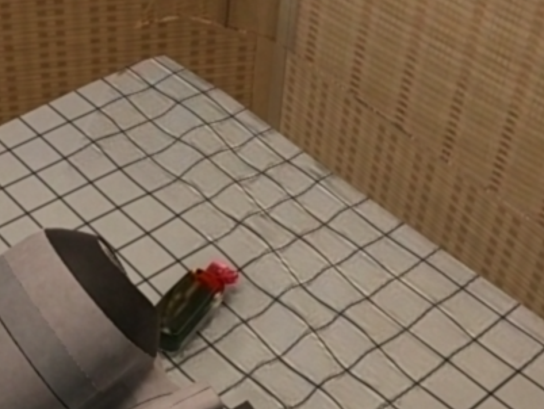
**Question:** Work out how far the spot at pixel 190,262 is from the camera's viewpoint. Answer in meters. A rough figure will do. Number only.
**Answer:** 1.05

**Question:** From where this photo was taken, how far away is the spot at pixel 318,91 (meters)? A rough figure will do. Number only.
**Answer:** 1.55

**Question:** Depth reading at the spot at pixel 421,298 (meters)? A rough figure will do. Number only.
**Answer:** 1.04

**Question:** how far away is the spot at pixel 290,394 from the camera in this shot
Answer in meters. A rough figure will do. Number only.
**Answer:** 0.93

